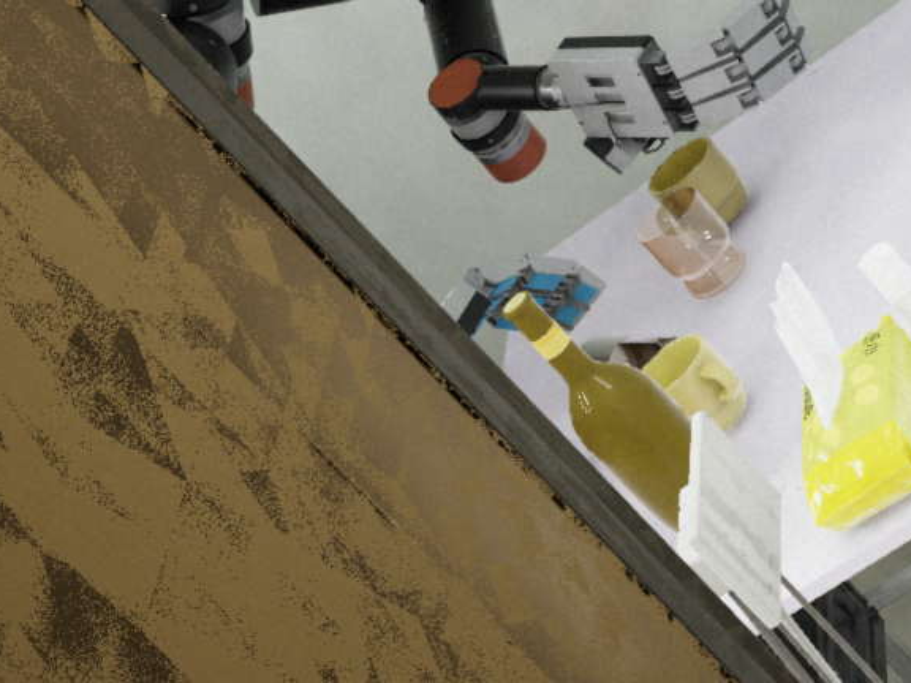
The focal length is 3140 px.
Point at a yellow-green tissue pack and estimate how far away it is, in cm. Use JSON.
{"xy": [888, 433], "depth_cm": 253.1}
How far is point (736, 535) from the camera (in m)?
1.992
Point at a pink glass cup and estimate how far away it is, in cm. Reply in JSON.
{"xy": [695, 258], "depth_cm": 309.6}
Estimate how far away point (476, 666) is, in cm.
161.2
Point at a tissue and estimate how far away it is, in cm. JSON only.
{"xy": [791, 326], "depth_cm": 261.0}
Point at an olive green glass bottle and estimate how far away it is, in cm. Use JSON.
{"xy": [647, 419], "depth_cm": 271.3}
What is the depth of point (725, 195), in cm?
322.5
